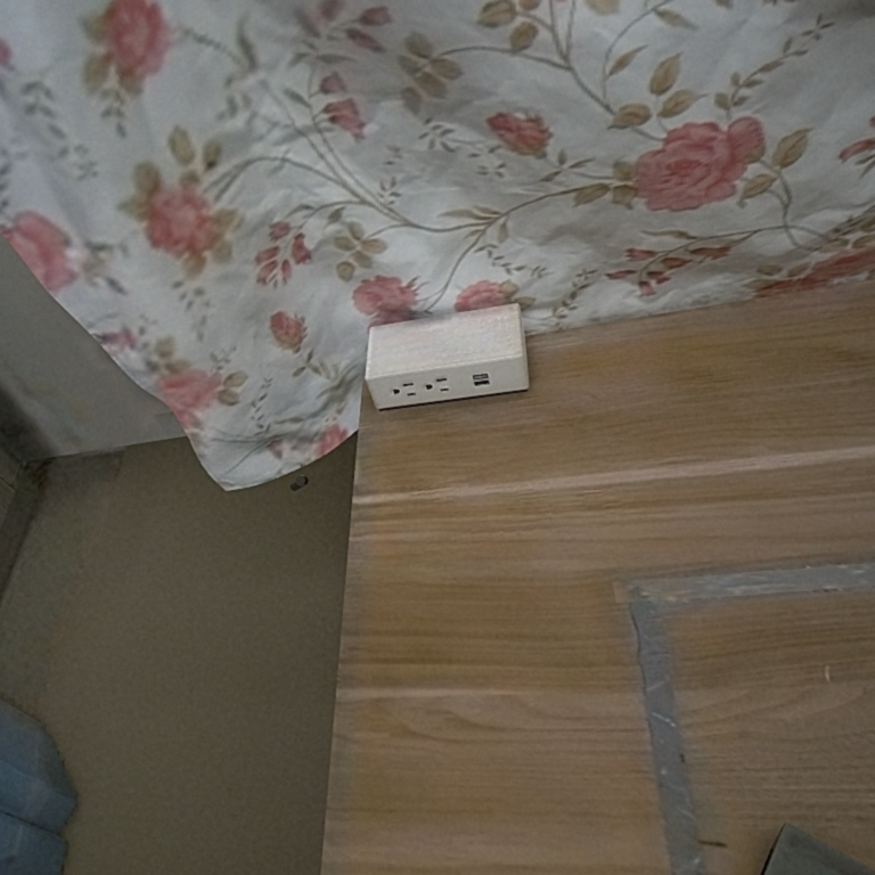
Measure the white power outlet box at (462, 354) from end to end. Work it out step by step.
Real span ≈ 14.1 cm
Endpoints: (365, 369), (525, 346)
Span in the image = √((525 - 365)² + (369 - 346)²) = 162 px
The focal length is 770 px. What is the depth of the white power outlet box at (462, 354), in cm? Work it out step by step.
Distance from the camera = focal length · real span / span in the image = 770 · 14.1 / 162 = 67.0 cm
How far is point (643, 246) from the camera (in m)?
0.619
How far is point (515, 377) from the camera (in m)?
0.672
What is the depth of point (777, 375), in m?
0.620
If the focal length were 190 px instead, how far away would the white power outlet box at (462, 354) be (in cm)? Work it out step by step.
Distance from the camera = focal length · real span / span in the image = 190 · 14.1 / 162 = 16.5 cm
